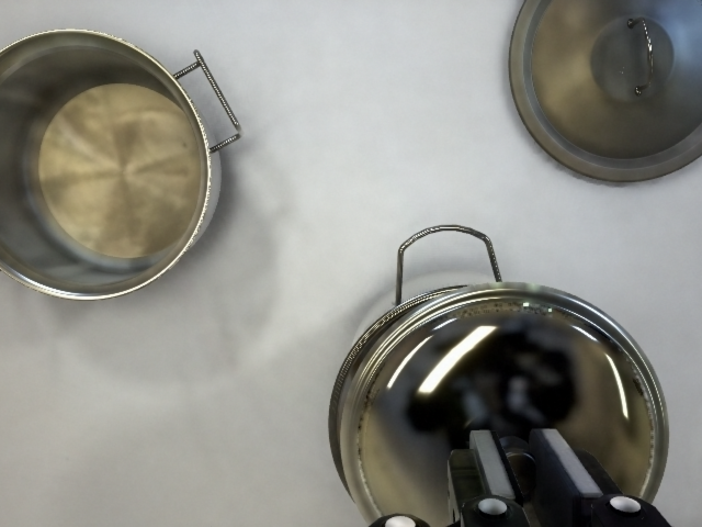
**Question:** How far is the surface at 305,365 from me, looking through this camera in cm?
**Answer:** Approx. 26.5 centimeters

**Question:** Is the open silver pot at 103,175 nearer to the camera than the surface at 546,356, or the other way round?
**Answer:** The surface at 546,356

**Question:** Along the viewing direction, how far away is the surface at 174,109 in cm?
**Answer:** Approx. 25.4 centimeters

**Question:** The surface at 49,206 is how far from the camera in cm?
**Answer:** Approx. 26.2 centimeters

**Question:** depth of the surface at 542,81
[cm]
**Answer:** Approx. 24.3 centimeters

